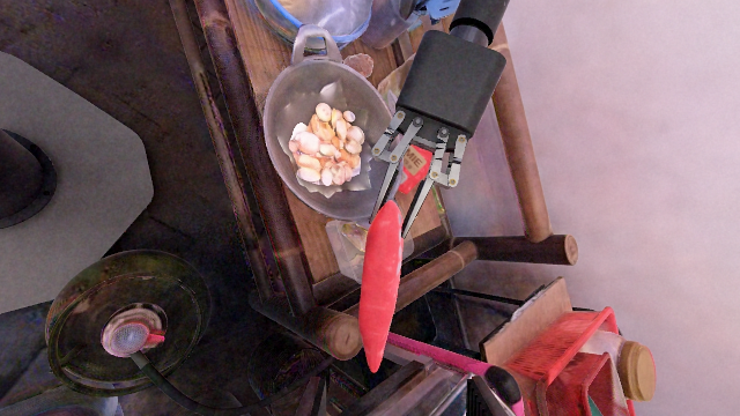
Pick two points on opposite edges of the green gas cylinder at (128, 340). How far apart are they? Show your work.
Actual span ≈ 26.9 cm
Edges: (128, 251), (128, 394)
Span in the image = 394 - 251 = 143 px
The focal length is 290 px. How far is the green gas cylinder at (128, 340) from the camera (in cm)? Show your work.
Distance from the camera = focal length · actual span / span in the image = 290 · 26.9 / 143 = 54.6 cm
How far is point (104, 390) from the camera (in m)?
0.44
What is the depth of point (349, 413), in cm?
34.9
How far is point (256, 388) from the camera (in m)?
0.75
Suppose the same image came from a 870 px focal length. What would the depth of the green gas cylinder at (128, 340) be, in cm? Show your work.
Distance from the camera = focal length · actual span / span in the image = 870 · 26.9 / 143 = 163.7 cm
